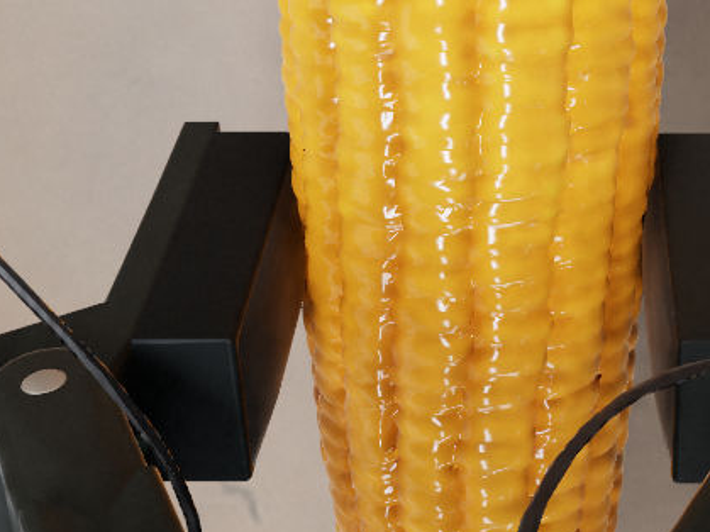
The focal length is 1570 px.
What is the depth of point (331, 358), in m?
0.192
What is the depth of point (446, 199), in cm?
17.4
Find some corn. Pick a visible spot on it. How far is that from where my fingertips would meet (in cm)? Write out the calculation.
Where the fingertips would meet: at (480, 175), depth ~ 21.4 cm
Corn: at (510, 299), depth ~ 17.9 cm
Forward = object depth - fingertip depth = 17.9 - 21.4 = -3.5 cm
Right of the fingertips ~ 0.5 cm
Down from the fingertips ~ 1.3 cm
Distance = sqrt(forward**2 + right**2 + down**2) = sqrt((-3.5)**2 + 0.5**2 + 1.3**2) = 3.8 cm
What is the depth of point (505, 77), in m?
0.169
